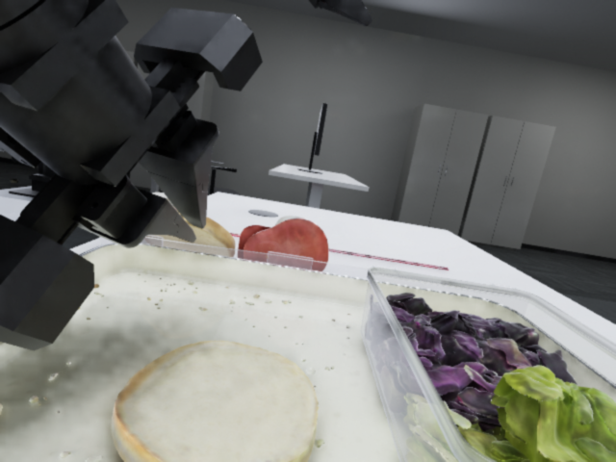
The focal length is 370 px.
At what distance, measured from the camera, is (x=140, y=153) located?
0.525ft

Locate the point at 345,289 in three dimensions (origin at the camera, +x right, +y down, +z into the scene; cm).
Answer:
(3.4, 5.4, 34.2)

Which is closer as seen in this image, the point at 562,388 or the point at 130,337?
the point at 562,388

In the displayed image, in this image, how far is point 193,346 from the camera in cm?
21.0

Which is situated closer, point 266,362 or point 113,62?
point 113,62

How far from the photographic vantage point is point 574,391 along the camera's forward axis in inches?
6.59

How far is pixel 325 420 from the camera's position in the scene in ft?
0.607

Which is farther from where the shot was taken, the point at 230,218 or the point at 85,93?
the point at 230,218

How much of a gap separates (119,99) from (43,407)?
0.452 feet

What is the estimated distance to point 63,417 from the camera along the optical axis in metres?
0.160

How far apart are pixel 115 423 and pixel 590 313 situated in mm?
516

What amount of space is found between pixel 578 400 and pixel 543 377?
18mm

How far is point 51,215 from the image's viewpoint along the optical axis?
15.7 cm

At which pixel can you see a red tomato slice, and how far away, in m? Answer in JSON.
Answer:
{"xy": [304, 238], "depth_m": 0.350}

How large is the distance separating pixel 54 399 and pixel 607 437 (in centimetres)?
23.7

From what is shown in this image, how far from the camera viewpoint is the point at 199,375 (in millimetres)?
184

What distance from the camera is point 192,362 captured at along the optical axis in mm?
193

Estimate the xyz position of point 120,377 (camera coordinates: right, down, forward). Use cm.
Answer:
(-9.7, 7.6, 19.0)
